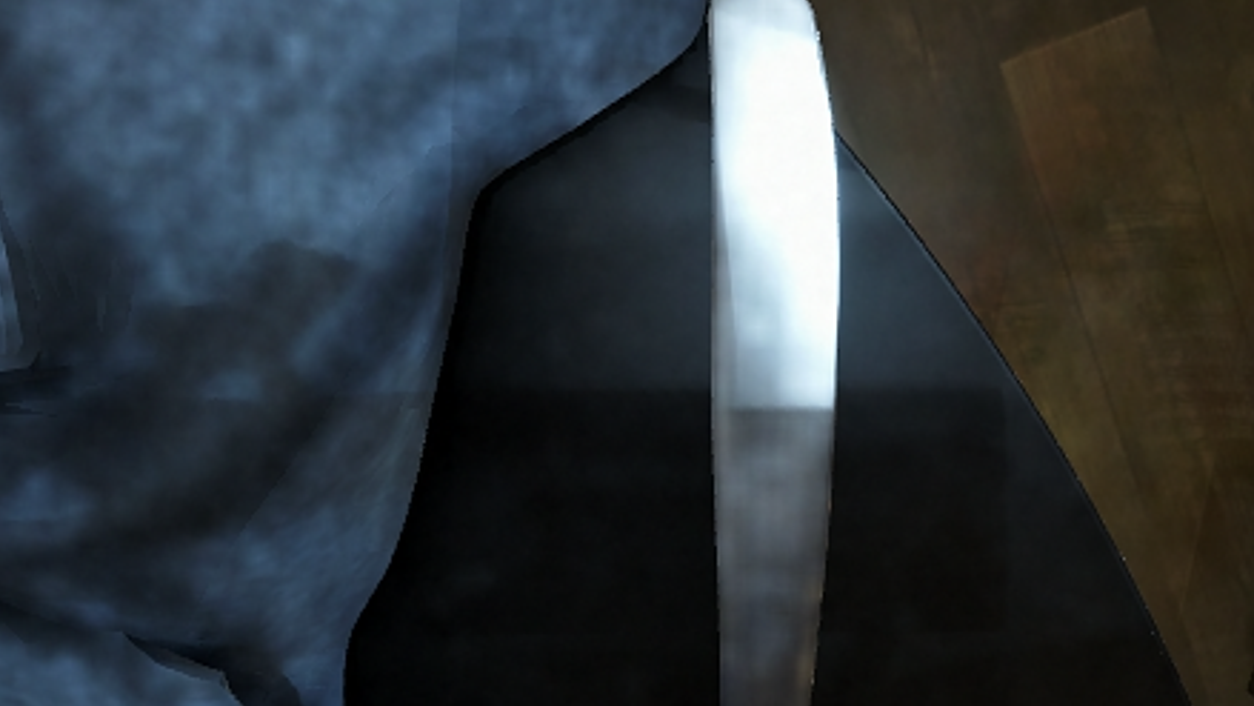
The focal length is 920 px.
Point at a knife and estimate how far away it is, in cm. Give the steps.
Location: (764, 407)
Endpoints: (714, 476), (830, 475)
Size in the image = sqrt((830 - 714)^2 + (476 - 475)^2) = 116 px
Physical size: about 1.6 cm
Distance = focal length * physical size / size in the image = 920 * 1.6 / 116 = 12.7 cm
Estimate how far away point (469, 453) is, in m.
0.191
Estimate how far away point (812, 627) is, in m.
0.127
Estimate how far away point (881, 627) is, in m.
0.198
